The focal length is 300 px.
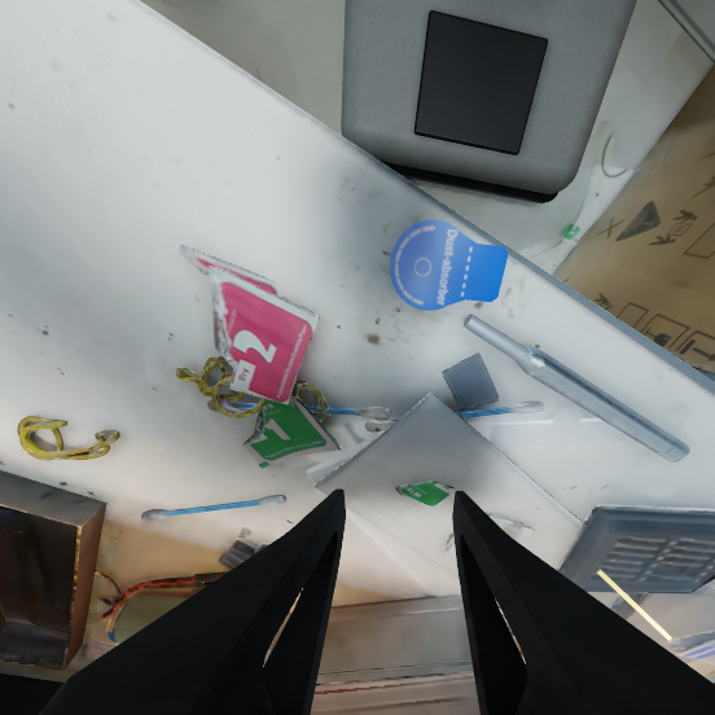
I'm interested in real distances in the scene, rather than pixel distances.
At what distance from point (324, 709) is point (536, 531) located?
16.1 cm

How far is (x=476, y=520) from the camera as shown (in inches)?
2.84

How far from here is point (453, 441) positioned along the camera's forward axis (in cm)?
13.0

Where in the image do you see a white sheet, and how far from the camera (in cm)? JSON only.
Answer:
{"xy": [368, 487], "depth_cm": 14.9}

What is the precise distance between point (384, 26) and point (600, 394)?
709 mm

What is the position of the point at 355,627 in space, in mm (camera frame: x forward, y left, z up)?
(174, -1, -189)

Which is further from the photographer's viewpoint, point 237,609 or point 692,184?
point 692,184

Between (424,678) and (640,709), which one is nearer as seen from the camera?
(640,709)

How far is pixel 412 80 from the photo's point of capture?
59.4cm

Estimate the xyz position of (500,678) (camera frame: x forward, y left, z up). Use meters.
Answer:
(0.056, -0.037, -0.083)

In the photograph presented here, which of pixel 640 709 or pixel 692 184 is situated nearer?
pixel 640 709

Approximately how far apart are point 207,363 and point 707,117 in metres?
1.050

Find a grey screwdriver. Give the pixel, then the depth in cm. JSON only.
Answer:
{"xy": [667, 444], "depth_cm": 10.8}

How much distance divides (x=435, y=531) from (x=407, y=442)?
7.0cm

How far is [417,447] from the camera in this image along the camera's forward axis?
0.134 meters

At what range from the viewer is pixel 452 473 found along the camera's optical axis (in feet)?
0.449

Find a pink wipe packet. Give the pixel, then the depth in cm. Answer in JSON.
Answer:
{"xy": [263, 364], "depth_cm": 12.5}

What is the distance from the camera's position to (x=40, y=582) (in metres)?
0.211

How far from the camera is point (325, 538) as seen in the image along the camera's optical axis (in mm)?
80

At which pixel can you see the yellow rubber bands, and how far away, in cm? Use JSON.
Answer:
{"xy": [23, 429], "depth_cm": 15.9}

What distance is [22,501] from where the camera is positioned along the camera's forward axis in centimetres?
16.4
